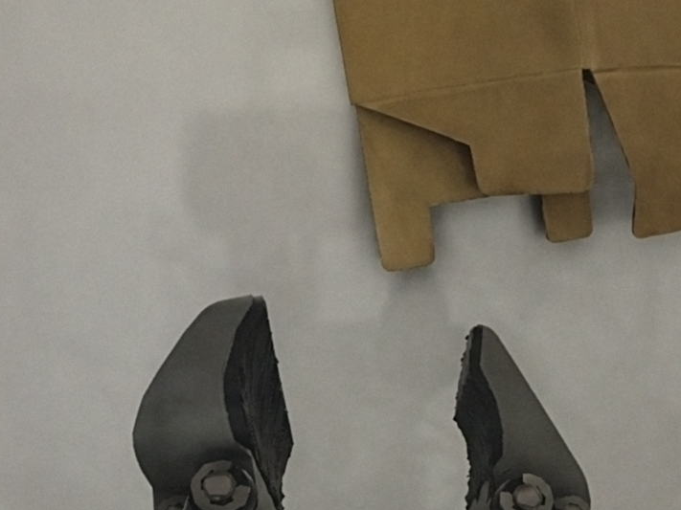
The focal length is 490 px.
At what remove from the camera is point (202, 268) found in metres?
0.181

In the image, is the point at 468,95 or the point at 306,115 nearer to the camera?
the point at 468,95

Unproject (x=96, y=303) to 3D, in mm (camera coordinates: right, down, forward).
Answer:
(-103, 22, 188)

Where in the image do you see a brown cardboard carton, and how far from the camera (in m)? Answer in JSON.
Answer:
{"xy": [508, 51], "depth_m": 0.124}

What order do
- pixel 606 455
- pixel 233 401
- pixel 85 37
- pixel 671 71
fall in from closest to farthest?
pixel 233 401 < pixel 671 71 < pixel 85 37 < pixel 606 455

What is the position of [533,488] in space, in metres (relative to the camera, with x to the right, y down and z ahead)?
(0.031, 0.039, 0.069)

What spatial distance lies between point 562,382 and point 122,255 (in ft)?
0.622

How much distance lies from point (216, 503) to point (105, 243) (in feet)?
0.475

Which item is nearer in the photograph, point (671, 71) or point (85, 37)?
point (671, 71)

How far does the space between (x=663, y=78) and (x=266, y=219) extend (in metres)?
0.141

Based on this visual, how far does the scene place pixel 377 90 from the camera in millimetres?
153

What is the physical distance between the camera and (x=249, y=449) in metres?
0.075

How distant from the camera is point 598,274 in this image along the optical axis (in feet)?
0.574

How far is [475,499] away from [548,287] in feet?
0.363

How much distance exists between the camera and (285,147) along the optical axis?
0.168 meters

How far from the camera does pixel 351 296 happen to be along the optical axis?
0.181m

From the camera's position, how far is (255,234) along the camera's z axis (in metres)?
0.177

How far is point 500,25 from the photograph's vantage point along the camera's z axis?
123 mm
